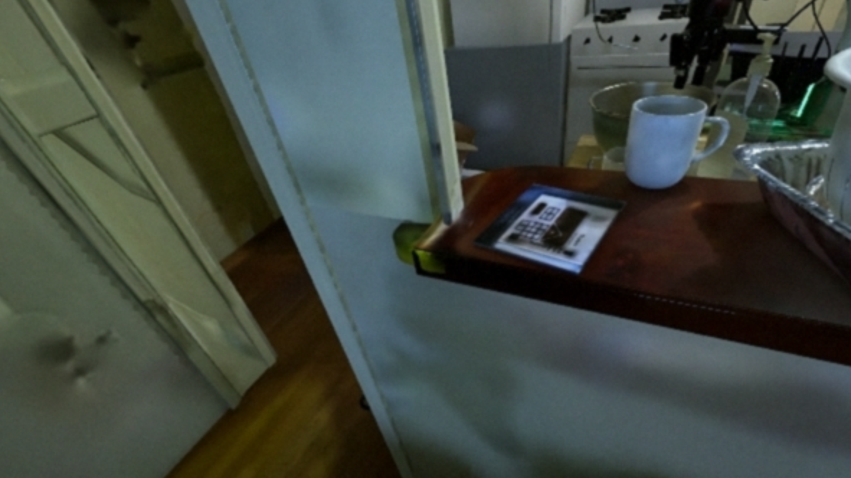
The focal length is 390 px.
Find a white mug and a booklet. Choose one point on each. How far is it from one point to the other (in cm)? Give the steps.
White mug: pixel (651, 120), depth ≈ 46.7 cm
Booklet: pixel (547, 225), depth ≈ 48.3 cm
Offset across the image ≈ 17.1 cm
Depth offset = 48.3 - 46.7 = 1.6 cm
Total distance = √(offset across the image² + depth offset²) = √(17.1² + 1.6²) = 17.2 cm
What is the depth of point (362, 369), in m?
0.876
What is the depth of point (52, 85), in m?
0.984
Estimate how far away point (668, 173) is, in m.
0.497
